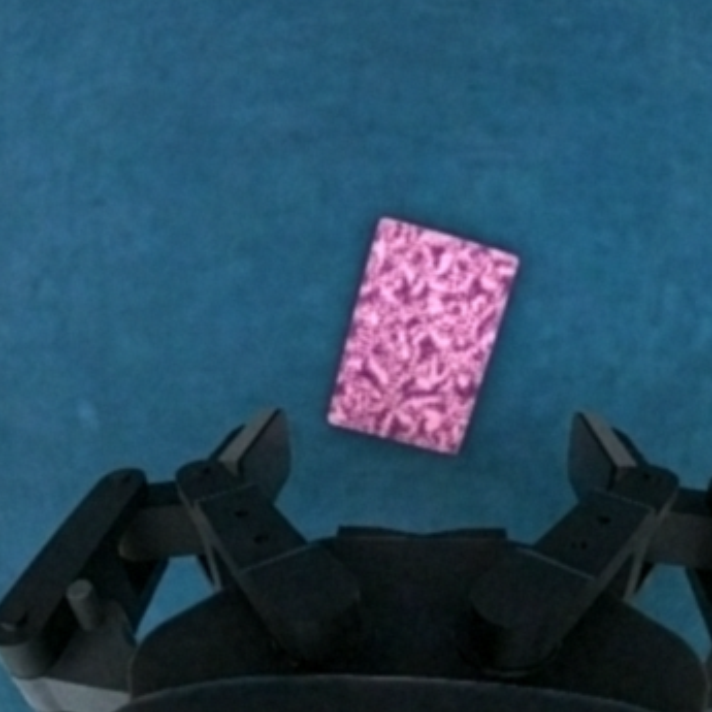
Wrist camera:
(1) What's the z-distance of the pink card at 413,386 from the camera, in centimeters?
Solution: Roughly 20.8 cm.
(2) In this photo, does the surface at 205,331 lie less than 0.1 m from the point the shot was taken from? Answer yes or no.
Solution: No.
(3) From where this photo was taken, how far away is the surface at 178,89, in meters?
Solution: Roughly 0.197 m.
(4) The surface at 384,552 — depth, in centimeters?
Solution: Roughly 8.2 cm.
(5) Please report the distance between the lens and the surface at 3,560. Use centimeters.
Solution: Roughly 26.1 cm.
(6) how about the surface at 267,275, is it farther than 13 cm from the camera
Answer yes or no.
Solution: Yes.
